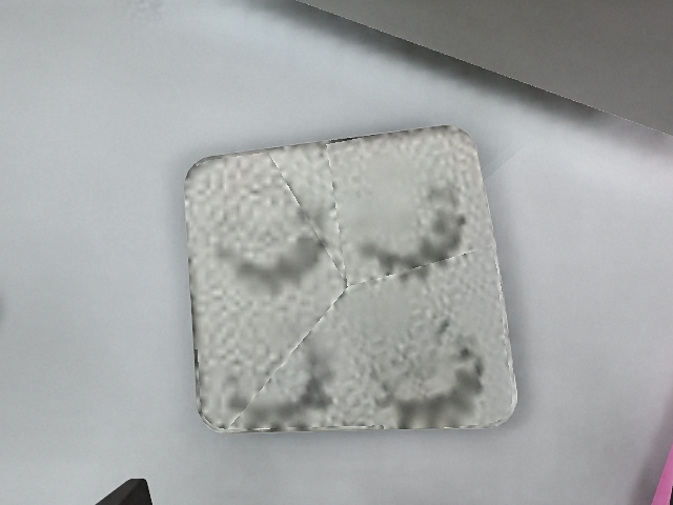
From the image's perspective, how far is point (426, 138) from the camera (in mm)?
162

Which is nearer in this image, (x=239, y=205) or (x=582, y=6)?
(x=582, y=6)

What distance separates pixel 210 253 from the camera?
6.35 inches

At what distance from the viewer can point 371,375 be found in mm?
159

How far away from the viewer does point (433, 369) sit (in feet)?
0.522

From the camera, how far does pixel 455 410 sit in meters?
0.159

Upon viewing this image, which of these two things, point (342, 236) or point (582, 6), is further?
point (342, 236)

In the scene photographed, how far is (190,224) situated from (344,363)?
5.2 centimetres

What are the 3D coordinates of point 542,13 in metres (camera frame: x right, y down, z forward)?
(0.038, -0.045, 0.120)

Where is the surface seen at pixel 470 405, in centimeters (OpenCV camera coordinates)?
(3.3, 3.8, 15.9)

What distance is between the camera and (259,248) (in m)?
0.161

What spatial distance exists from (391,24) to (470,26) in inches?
0.83

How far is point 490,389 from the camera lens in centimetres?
15.9

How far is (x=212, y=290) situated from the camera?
16.1 centimetres

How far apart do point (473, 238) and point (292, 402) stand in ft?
0.200

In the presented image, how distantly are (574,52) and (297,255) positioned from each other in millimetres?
78

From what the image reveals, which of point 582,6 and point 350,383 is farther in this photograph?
point 350,383
